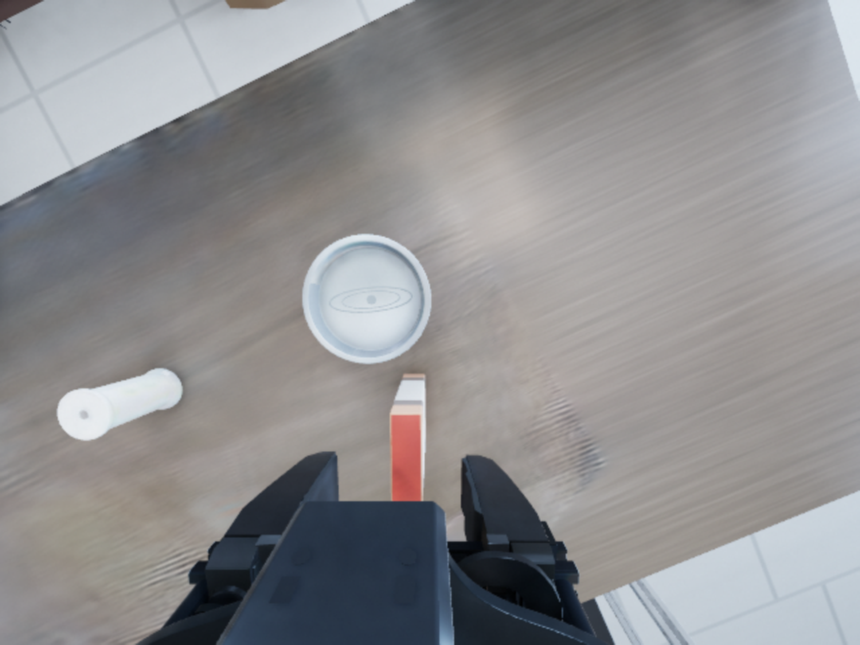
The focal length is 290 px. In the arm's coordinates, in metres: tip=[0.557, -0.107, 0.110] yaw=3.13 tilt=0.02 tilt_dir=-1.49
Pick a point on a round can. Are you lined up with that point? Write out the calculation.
Round can: at (387, 290)
Going straight down, the gripper lands at: (403, 455)
Error right in the image ≈ -0.009 m
Error up in the image ≈ 0.079 m
Image right, in the arm's axes = (cos(yaw), sin(yaw)) = (cos(3.13), sin(3.13)) = (-1.000, 0.012)
Image up, in the arm's axes = (-sin(yaw), cos(yaw)) = (-0.012, -1.000)
Move = error right × image right + error up × image up = -0.009 × (-1.000, 0.012) + 0.079 × (-0.012, -1.000) = (0.008, -0.079) m
New position = tip + move = (0.557, -0.107) + (0.008, -0.079) = (0.565, -0.186) m
Length of the move = √(0.008² + (-0.079)²) = 0.079 m
Lined up (within 0.02 m)? 0.079 ≥ 0.02, so no
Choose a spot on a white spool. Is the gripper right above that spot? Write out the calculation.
White spool: at (165, 390)
Going straight down, the gripper lands at: (403, 455)
Error right in the image ≈ -0.168 m
Error up in the image ≈ 0.011 m
Image right, in the arm's axes = (cos(yaw), sin(yaw)) = (cos(3.13), sin(3.13)) = (-1.000, 0.012)
Image up, in the arm's axes = (-sin(yaw), cos(yaw)) = (-0.012, -1.000)
Move = error right × image right + error up × image up = -0.168 × (-1.000, 0.012) + 0.011 × (-0.012, -1.000) = (0.168, -0.013) m
New position = tip + move = (0.557, -0.107) + (0.168, -0.013) = (0.725, -0.120) m
Length of the move = √(0.168² + (-0.013)²) = 0.169 m
Lined up (within 0.02 m)? 0.169 ≥ 0.02, so no
